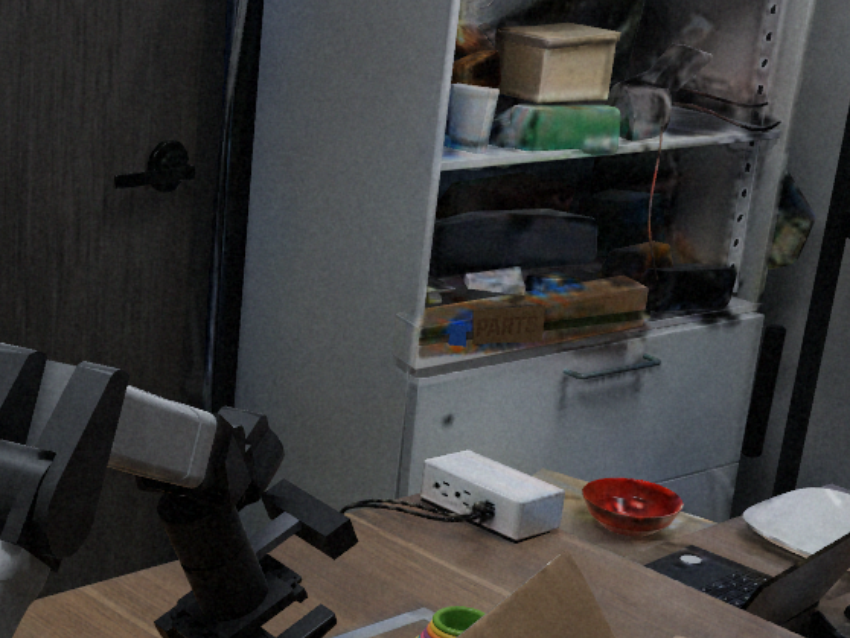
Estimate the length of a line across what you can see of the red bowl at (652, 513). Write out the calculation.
Physical size ≈ 14.1 cm
Opposite edges: (586, 507), (682, 507)
Size in the image = 682 − 586 = 96 px
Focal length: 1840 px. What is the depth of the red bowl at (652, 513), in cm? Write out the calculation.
Depth = focal length × physical size / size in the image = 1840 × 14.1 / 96 = 270.2 cm
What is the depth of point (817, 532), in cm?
241.2
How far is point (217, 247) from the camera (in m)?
3.206
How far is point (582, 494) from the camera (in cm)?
265.0
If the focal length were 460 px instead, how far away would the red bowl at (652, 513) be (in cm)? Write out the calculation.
Depth = focal length × physical size / size in the image = 460 × 14.1 / 96 = 67.6 cm
